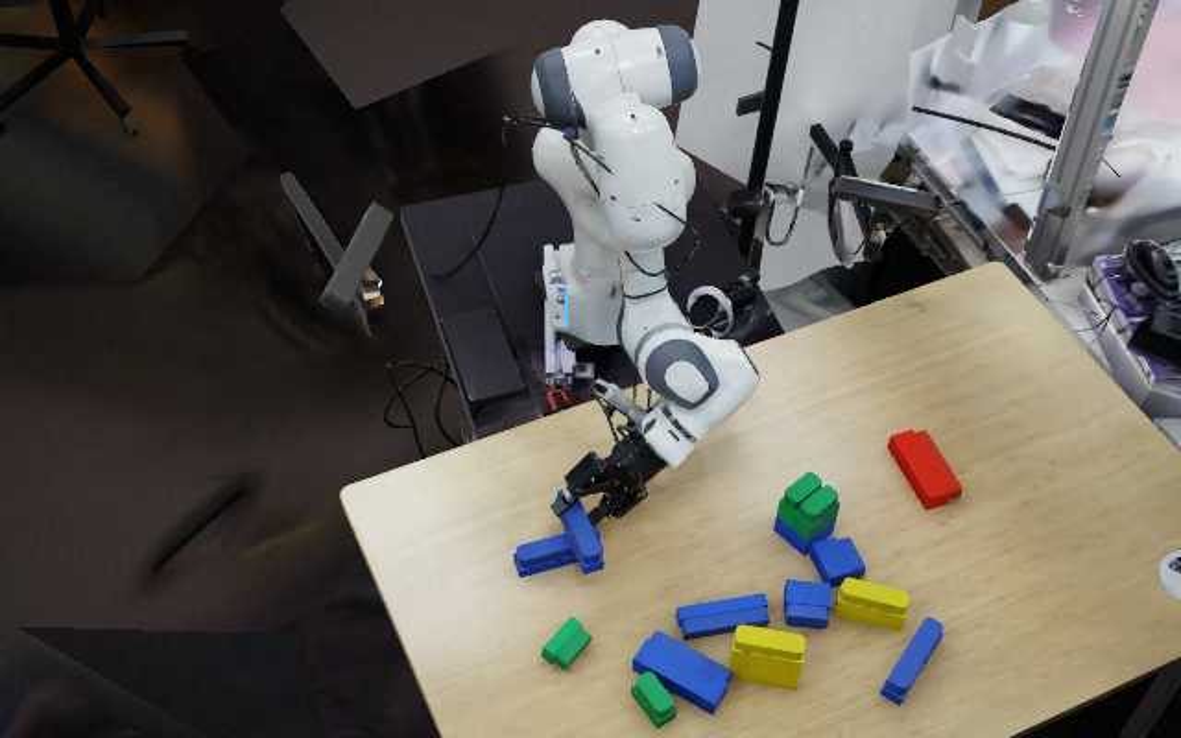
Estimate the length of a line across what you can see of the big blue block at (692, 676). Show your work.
Physical size ~ 12.9 cm
Edge pixels: (641, 647), (724, 694)
Apparent size = sqrt((724 - 641)**2 + (694 - 647)**2) = 95 px
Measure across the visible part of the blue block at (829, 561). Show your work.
Physical size ~ 6.4 cm
Edge pixels: (815, 569), (855, 549)
Apparent size = sqrt((855 - 815)**2 + (569 - 549)**2) = 45 px
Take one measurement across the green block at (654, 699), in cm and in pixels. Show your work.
Physical size ~ 7.2 cm
Edge pixels: (637, 677), (670, 721)
Apparent size = sqrt((670 - 637)**2 + (721 - 677)**2) = 55 px
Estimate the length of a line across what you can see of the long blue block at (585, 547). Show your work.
Physical size ~ 9.5 cm
Edge pixels: (570, 509), (595, 569)
Apparent size = sqrt((595 - 570)**2 + (569 - 509)**2) = 65 px
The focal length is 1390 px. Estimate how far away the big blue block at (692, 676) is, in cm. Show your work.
Depth = focal length * physical size / apparent size = 1390 * 12.9 / 95 = 188.7 cm
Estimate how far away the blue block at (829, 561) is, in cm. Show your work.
Depth = focal length * physical size / apparent size = 1390 * 6.4 / 45 = 197.7 cm
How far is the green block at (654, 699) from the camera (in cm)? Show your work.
Depth = focal length * physical size / apparent size = 1390 * 7.2 / 55 = 182.0 cm
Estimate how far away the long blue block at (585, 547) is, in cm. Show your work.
Depth = focal length * physical size / apparent size = 1390 * 9.5 / 65 = 203.2 cm
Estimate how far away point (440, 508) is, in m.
2.09
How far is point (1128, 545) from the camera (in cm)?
206.2
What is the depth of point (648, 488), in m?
2.12
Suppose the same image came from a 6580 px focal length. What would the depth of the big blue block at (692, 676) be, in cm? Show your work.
Depth = focal length * physical size / apparent size = 6580 * 12.9 / 95 = 893.5 cm
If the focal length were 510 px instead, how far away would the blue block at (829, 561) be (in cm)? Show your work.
Depth = focal length * physical size / apparent size = 510 * 6.4 / 45 = 72.5 cm
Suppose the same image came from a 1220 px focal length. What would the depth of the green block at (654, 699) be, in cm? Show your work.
Depth = focal length * physical size / apparent size = 1220 * 7.2 / 55 = 159.7 cm
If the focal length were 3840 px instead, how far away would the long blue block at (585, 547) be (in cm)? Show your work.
Depth = focal length * physical size / apparent size = 3840 * 9.5 / 65 = 561.2 cm
